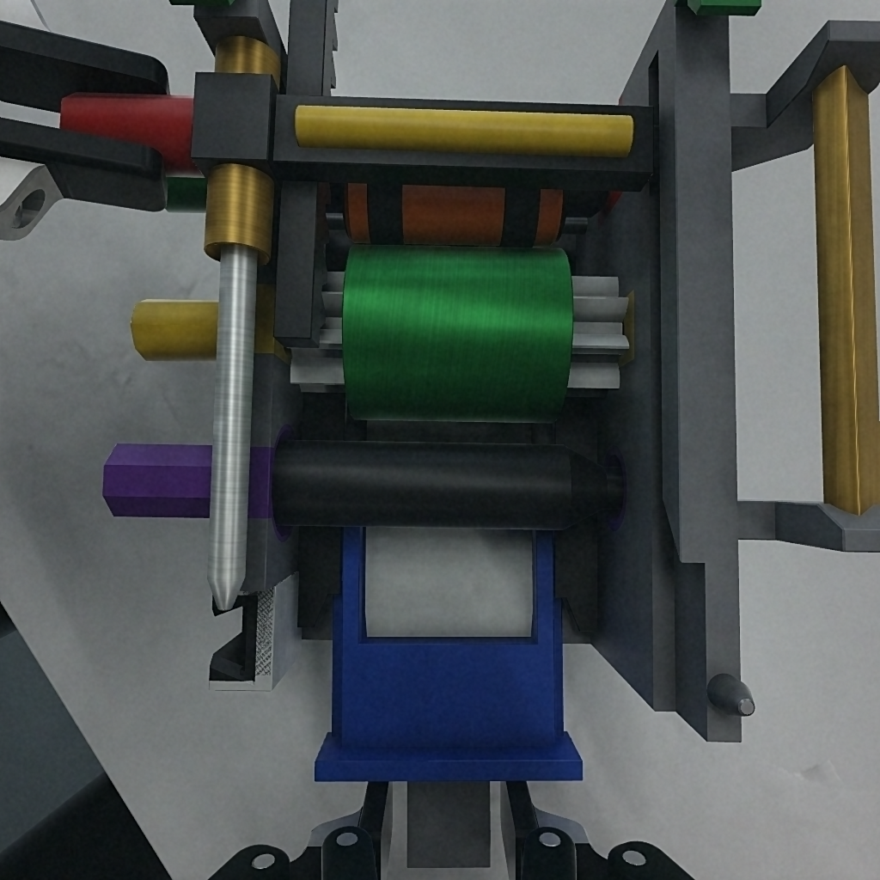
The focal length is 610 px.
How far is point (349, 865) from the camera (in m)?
0.14
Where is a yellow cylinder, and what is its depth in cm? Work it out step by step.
Location: (153, 326)
Endpoints: (174, 361), (175, 299)
Size in pixels = √((175 - 174)² + (361 - 299)²) = 62 px
Physical size ≈ 1.7 cm
Distance = focal length · physical size / size in pixels = 610 · 1.7 / 62 = 16.7 cm
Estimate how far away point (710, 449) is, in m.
0.12
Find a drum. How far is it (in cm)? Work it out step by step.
Location: (418, 326)
Endpoints: (456, 421), (459, 246)
Size in pixels = √((459 - 456)² + (421 - 246)²) = 175 px
Physical size ≈ 4.5 cm
Distance = focal length · physical size / size in pixels = 610 · 4.5 / 175 = 15.7 cm
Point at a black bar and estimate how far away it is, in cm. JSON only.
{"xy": [406, 139], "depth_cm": 13.4}
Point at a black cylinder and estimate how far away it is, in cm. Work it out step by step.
Location: (405, 485)
Endpoints: (447, 528), (448, 442)
Size in pixels = √((448 - 447)² + (528 - 442)²) = 86 px
Physical size ≈ 2.3 cm
Distance = focal length · physical size / size in pixels = 610 · 2.3 / 86 = 16.3 cm
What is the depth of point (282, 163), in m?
0.14
